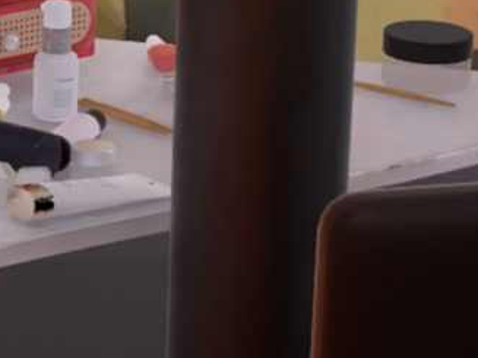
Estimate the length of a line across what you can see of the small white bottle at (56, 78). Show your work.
True size: about 5.9 cm
Opposite edges: (56, 54), (56, 120)
Apparent size = 120 - 54 = 66 px
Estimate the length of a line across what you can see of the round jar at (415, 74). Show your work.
True size: about 8.1 cm
Opposite edges: (381, 72), (470, 78)
Apparent size = sqrt((470 - 381)^2 + (78 - 72)^2) = 89 px
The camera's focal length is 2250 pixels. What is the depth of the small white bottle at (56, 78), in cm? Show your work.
Depth = focal length * true size / apparent size = 2250 * 5.9 / 66 = 201.1 cm
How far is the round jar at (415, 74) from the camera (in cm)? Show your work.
Depth = focal length * true size / apparent size = 2250 * 8.1 / 89 = 204.8 cm
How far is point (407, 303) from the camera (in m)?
1.035
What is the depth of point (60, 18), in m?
1.940
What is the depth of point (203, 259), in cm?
161.7
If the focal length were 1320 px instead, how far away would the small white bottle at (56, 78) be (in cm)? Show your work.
Depth = focal length * true size / apparent size = 1320 * 5.9 / 66 = 118.0 cm
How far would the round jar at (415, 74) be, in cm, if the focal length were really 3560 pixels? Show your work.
Depth = focal length * true size / apparent size = 3560 * 8.1 / 89 = 324.0 cm
